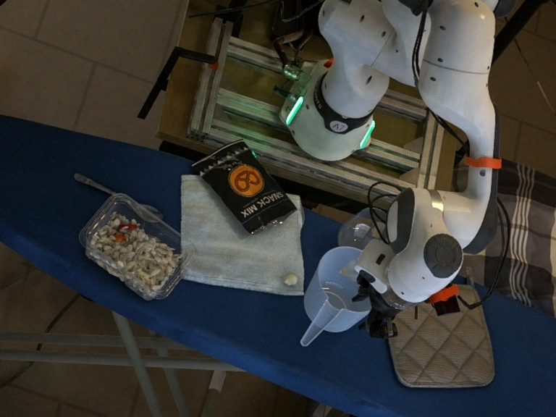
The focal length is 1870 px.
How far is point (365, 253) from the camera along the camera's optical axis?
312.2cm

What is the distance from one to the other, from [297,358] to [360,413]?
0.155 metres

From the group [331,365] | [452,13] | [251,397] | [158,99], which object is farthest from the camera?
[158,99]

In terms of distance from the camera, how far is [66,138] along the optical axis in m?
3.408

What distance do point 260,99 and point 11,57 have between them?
3.370 ft

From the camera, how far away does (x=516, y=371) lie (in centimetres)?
349.8

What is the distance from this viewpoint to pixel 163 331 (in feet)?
10.877

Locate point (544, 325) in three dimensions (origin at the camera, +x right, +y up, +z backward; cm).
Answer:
(50.9, -22.4, -357.4)

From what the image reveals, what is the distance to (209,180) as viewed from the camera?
3448mm

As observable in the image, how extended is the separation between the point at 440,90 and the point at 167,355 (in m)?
1.127

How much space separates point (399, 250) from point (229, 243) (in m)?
0.457

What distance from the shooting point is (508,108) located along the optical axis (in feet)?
16.242

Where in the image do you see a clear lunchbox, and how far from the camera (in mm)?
[150, 226], 3312 mm

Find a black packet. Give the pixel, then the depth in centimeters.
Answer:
(248, 190), 344.4 centimeters

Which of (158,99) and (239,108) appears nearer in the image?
(239,108)

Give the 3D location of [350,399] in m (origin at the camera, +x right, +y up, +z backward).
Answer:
(0.130, -0.343, -3.350)

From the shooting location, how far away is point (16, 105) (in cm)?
446.7

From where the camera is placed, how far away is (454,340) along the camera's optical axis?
3470mm

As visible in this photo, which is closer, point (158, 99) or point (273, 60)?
point (273, 60)
